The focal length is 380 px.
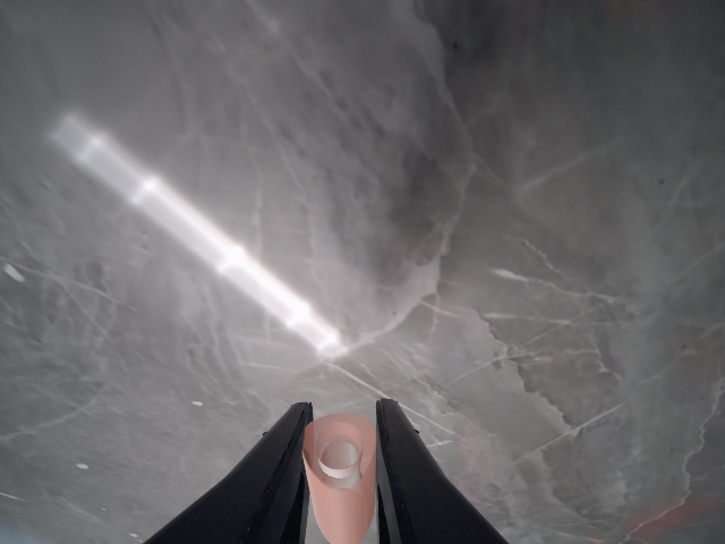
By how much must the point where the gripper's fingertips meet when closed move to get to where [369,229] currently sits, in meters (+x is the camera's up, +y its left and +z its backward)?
(0.047, -0.006, -0.012)

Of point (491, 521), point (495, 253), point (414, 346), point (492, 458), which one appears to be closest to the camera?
point (495, 253)

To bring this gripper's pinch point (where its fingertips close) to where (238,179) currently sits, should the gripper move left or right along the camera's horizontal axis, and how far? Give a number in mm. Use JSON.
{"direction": "left", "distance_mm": 26}

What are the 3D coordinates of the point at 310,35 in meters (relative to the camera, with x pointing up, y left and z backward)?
(0.047, 0.010, -0.075)

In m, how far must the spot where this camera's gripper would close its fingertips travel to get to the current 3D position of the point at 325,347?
0.039

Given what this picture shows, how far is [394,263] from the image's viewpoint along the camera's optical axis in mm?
106

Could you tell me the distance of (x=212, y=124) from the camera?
0.278 feet

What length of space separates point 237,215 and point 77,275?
5.2cm

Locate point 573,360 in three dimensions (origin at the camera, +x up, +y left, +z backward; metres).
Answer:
(-0.031, -0.073, -0.130)

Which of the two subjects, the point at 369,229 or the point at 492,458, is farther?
the point at 492,458

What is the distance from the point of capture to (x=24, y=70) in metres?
0.078

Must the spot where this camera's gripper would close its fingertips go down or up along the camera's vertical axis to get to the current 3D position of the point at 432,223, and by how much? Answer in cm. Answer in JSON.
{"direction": "up", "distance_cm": 4.9}

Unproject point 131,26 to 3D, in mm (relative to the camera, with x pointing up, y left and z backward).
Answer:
(48, 45, -74)

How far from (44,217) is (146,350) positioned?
5.0 cm

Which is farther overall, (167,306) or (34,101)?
(167,306)

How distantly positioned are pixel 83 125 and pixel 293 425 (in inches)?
3.17

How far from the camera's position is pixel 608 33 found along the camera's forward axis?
76 mm

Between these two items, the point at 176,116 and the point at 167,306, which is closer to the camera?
the point at 176,116

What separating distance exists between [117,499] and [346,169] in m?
0.198

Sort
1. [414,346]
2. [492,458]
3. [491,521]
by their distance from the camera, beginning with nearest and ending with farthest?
[414,346]
[492,458]
[491,521]

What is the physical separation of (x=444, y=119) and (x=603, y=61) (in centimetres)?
3.4

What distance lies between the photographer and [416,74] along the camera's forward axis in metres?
0.079

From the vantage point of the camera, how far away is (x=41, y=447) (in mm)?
156

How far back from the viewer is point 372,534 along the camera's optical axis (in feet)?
0.677

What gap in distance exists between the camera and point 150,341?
0.402 ft

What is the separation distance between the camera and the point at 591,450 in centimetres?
16.1

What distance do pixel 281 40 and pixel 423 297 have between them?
74 mm
